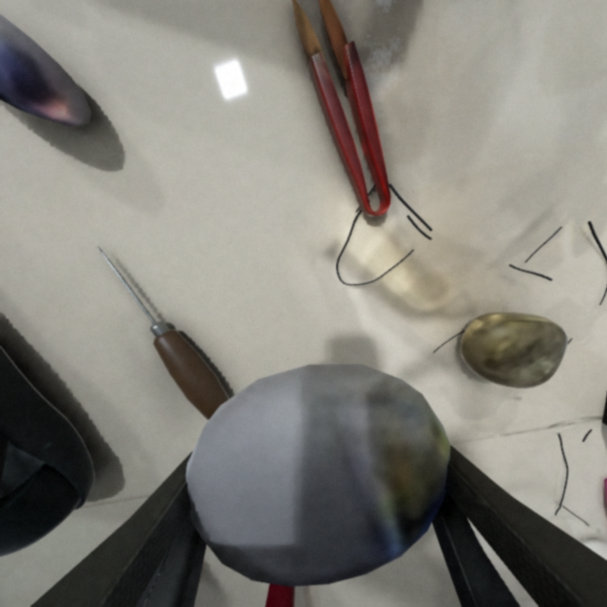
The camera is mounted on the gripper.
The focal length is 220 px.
### From the camera, how far is the awl seen at (x=198, y=376) in mm?
About 153 millimetres.

### Tell me how far it is between the awl seen at (x=198, y=376) and the red thread snips seen at (x=307, y=35). [mm]
200 millimetres or so.

### Where along the depth axis is the red thread snips seen at (x=307, y=35), counting from the camera in mm?
Looks like 109 millimetres.

### am i right that point (x=201, y=150) is further from camera than point (x=258, y=366)
Write 1 for yes and 0 for no.
0

### At what distance from the camera does point (x=320, y=293) appear in mm?
About 157 millimetres from the camera.

### From where this photo was taken, how far away is point (x=369, y=46) in mm?
Somewhere near 116 millimetres.

### Find the depth of point (x=510, y=133). [mm]
That's 131 millimetres.

